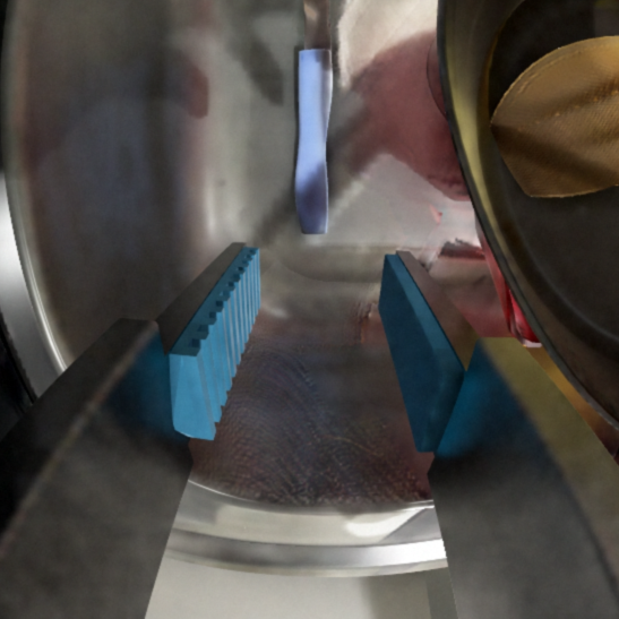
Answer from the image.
In this image, is the blue handled utensil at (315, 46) less than 200 mm from the tips of the fingers? True or false?
true

In this image, is the wooden spoon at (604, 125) less than 89 mm from the tips of the fingers? True or false?
false

In this image, is the surface at (587, 79) less than 90 mm from the tips of the fingers? True or false?
false

In this image, is the surface at (581, 113) less than 200 mm from the tips of the fingers? True or false?
true

